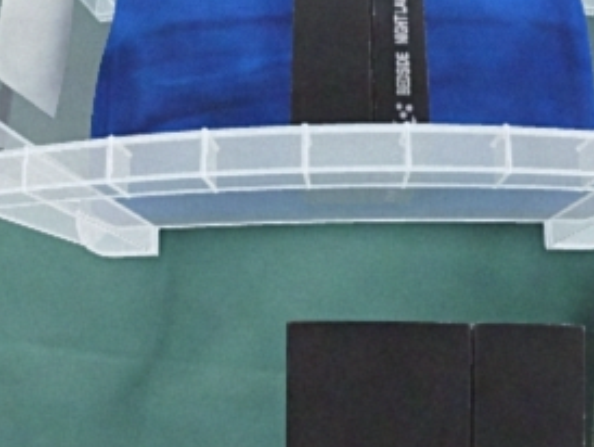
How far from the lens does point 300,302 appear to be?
34.0 centimetres

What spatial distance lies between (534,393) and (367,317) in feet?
0.784

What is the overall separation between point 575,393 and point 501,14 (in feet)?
0.960

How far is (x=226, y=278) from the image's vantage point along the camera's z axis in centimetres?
34.5

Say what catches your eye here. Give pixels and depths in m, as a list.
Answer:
- dark grey box (376, 382): 0.099 m

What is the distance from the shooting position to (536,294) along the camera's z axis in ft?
1.085

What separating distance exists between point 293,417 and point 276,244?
0.820 feet

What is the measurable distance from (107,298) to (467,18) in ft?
0.837

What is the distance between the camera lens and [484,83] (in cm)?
33.2

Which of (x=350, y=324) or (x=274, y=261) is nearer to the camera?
(x=350, y=324)

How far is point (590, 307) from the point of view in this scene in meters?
0.327

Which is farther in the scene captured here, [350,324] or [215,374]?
[215,374]

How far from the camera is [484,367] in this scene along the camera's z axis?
0.099 metres

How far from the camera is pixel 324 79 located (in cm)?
24.0

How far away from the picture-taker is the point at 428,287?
33.6 cm

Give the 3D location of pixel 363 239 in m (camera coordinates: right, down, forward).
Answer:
(0.036, 0.009, 0.344)

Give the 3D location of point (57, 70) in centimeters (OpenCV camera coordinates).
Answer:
(-11.4, -7.6, 28.8)

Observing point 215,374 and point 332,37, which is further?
point 215,374
